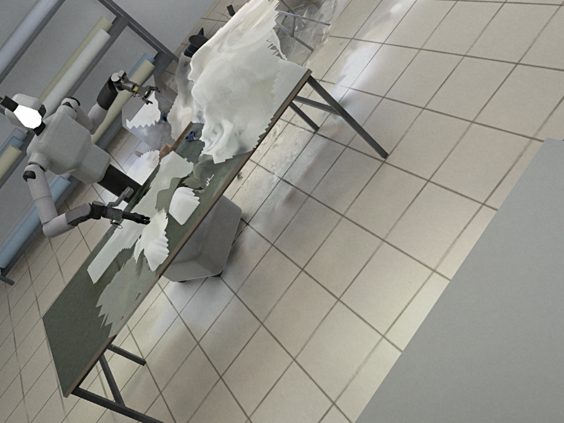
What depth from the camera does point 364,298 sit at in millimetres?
2671

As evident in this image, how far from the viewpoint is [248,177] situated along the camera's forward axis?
3.920 metres

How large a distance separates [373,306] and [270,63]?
3.824 ft

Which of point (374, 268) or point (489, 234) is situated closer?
point (489, 234)

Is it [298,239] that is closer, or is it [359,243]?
[359,243]

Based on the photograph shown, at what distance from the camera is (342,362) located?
256.3 cm

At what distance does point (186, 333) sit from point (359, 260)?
1.227 m

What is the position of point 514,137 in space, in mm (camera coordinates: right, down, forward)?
(1006, -320, 2580)

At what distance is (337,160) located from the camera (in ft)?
10.987

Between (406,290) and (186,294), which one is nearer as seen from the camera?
(406,290)

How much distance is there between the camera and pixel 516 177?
2.461 metres

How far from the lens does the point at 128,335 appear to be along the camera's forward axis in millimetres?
3892

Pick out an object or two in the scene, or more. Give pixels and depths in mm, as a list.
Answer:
- grey-green jagged sheet (122, 300): 2711 mm

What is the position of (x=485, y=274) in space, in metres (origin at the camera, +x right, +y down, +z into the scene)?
(0.505, 0.157, 1.478)

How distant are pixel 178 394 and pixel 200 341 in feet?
1.012

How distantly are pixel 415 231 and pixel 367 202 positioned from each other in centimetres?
38.7

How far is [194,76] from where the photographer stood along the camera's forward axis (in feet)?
10.201

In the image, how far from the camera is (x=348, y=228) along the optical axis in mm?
2989
